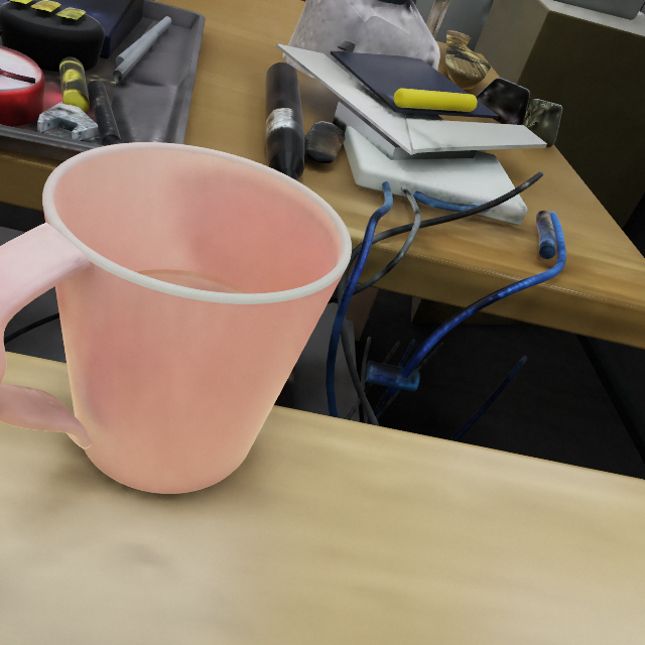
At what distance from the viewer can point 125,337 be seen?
0.380 ft

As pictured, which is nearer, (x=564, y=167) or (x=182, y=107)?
(x=182, y=107)

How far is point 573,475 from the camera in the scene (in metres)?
0.199

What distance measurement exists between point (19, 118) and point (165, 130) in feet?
0.371

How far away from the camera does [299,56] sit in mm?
684

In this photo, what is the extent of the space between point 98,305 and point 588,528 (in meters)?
0.149

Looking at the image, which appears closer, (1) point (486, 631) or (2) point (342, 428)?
(1) point (486, 631)

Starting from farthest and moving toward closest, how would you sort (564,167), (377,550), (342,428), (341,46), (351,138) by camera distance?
(564,167)
(341,46)
(351,138)
(342,428)
(377,550)

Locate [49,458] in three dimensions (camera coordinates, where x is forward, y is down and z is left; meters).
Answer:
(0.153, 0.033, 0.066)

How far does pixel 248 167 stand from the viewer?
15.7cm

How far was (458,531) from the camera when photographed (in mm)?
169

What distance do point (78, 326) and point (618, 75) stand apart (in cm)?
149.6

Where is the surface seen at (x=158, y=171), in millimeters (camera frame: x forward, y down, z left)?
(153, -36, 39)

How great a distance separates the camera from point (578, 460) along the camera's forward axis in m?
1.389

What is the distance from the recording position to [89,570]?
0.438 ft

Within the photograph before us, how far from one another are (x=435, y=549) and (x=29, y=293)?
11.6 centimetres

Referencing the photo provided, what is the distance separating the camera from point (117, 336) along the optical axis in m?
0.117
